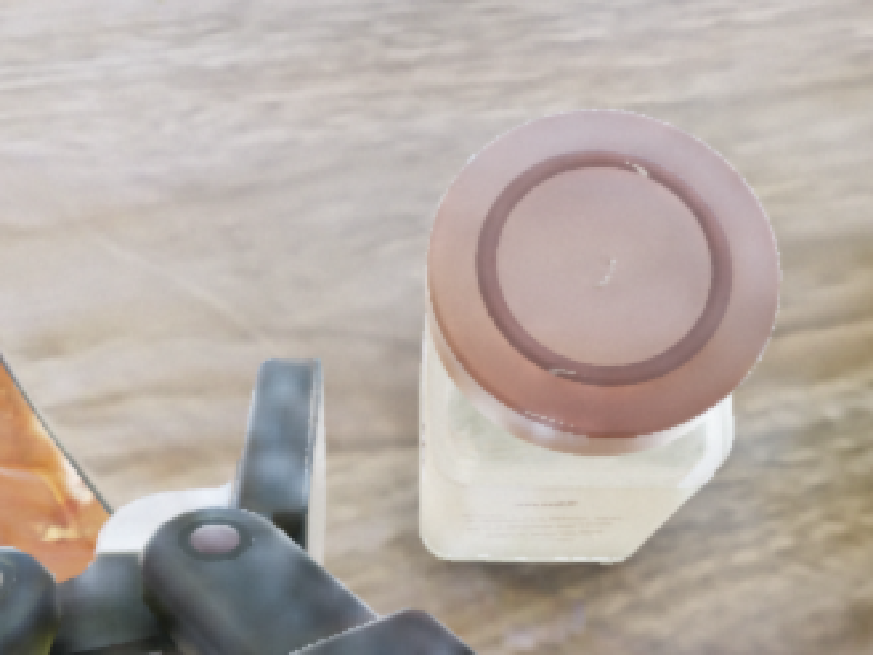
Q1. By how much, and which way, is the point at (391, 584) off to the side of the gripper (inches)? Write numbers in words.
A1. Left: one inch

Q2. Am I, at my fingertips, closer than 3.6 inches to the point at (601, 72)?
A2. No

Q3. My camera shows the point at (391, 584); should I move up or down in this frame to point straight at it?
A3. Down

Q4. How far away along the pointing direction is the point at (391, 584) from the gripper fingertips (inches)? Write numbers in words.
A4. Three inches

